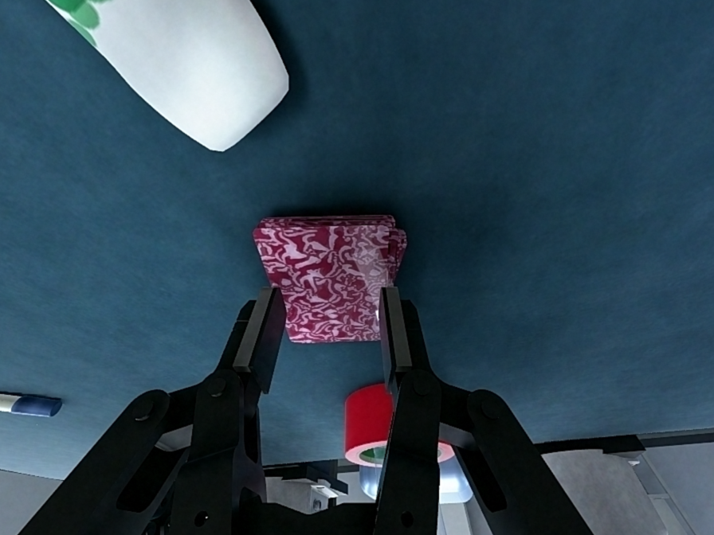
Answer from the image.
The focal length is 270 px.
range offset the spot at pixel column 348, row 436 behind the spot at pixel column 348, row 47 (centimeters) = 15
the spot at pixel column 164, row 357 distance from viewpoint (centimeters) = 21
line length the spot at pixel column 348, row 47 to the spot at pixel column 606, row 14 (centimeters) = 8
